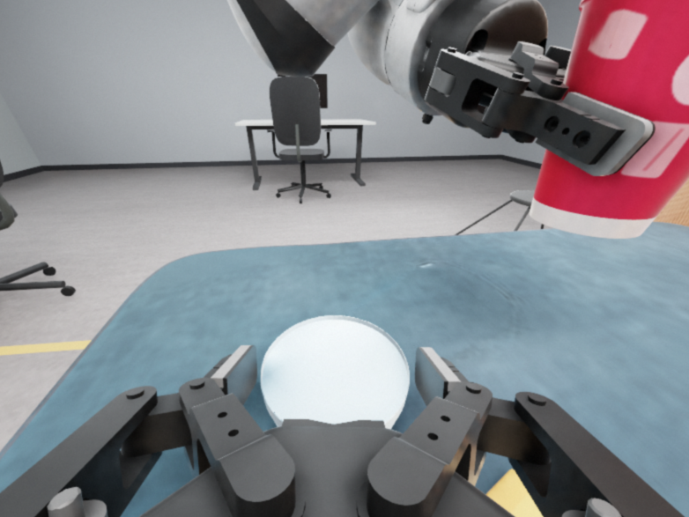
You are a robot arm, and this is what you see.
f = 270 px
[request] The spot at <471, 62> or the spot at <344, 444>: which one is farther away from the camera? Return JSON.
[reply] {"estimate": "spot at <471, 62>"}
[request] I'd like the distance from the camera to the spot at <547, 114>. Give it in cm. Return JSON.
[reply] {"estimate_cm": 14}
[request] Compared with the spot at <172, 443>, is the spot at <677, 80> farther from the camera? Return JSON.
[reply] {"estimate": true}
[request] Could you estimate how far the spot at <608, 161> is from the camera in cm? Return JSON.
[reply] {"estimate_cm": 12}
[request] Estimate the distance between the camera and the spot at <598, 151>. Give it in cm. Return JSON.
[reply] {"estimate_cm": 12}
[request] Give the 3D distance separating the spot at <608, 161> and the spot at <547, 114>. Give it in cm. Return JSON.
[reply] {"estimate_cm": 3}
